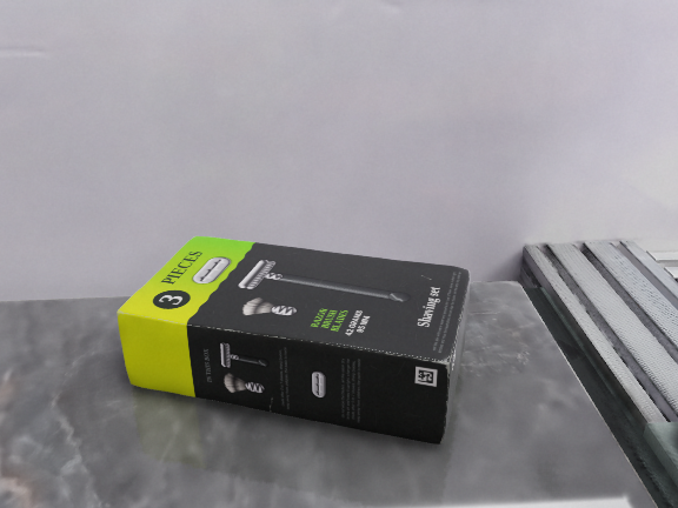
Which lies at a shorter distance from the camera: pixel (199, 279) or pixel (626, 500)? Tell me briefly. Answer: That's pixel (626, 500).
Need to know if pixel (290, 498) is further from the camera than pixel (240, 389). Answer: no
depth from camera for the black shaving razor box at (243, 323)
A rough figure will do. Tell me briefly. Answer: The black shaving razor box at (243, 323) sits about 35 cm away.
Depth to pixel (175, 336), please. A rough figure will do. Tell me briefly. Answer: Close to 36 cm.
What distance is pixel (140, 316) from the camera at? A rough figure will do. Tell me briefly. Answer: Somewhere near 36 cm.
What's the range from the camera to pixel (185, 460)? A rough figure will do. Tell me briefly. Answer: Its depth is about 33 cm.
